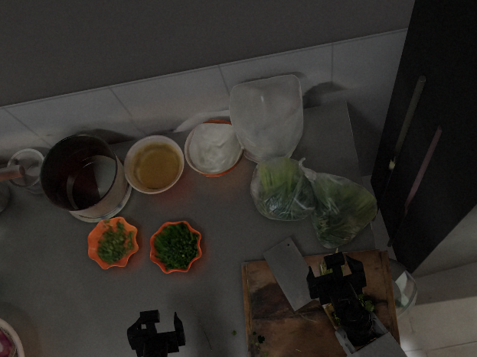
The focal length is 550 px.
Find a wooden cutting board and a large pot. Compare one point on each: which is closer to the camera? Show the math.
Wooden cutting board: pixel (275, 313), depth ≈ 155.8 cm
Large pot: pixel (101, 193), depth ≈ 174.7 cm
Compare the depths: 155.8 < 174.7
Closer to the camera: wooden cutting board
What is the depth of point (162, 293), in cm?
164.2
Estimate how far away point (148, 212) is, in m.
1.71
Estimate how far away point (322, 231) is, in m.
1.56
